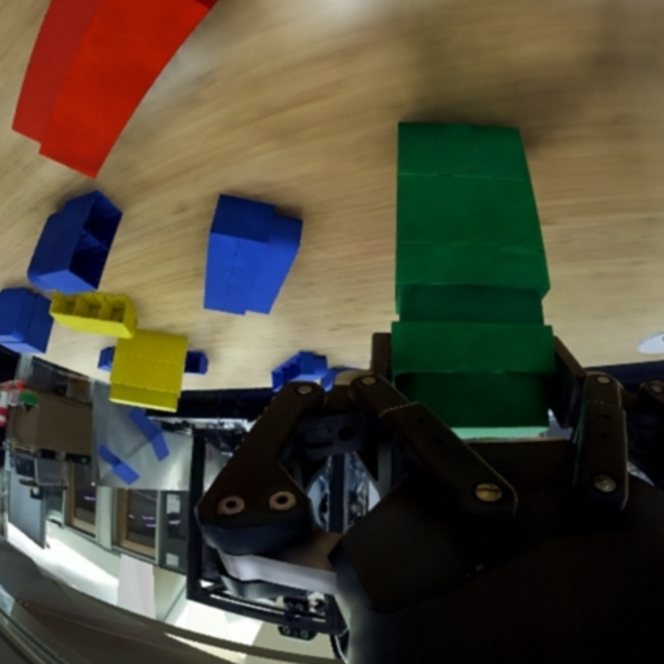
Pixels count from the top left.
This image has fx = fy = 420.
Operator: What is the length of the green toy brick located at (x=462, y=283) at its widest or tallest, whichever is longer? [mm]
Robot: 63 mm.
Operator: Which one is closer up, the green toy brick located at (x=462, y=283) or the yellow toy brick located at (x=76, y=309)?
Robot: The green toy brick.
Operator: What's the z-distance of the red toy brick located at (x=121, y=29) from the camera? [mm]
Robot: 100 mm.
